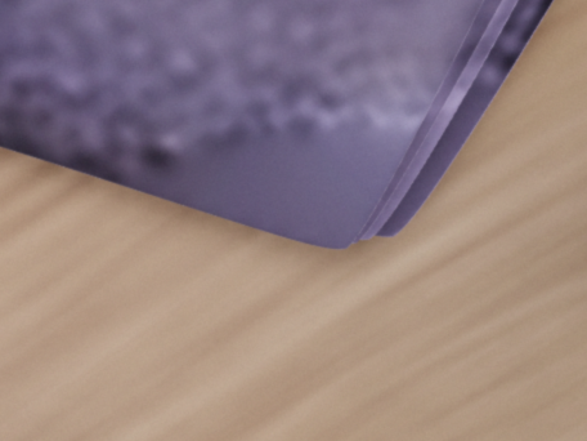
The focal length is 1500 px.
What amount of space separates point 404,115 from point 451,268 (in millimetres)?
29

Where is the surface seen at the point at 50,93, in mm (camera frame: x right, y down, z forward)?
(-27, -14, 170)

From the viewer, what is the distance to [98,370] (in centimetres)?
19.8

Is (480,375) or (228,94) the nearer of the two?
(228,94)

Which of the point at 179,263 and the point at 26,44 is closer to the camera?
the point at 26,44

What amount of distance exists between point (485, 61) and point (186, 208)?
4.2 centimetres

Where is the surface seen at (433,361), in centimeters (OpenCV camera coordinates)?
(1.9, 1.9, 20.1)

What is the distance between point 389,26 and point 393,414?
60 millimetres

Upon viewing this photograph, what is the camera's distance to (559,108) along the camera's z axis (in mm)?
185

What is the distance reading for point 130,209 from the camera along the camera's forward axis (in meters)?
0.19

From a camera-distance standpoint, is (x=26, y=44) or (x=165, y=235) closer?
(x=26, y=44)

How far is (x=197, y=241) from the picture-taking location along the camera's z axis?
19.0 centimetres

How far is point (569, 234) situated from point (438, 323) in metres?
0.02

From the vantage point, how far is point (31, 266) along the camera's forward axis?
19.1cm

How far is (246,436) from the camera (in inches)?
8.04

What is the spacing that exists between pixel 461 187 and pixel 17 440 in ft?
0.22

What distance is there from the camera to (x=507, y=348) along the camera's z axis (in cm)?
20.1

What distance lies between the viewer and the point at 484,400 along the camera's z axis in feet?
0.67

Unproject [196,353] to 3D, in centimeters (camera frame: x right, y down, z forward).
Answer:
(-1.3, 1.7, 19.8)

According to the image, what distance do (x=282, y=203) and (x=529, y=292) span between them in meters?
0.04

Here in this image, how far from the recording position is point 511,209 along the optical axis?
191 millimetres
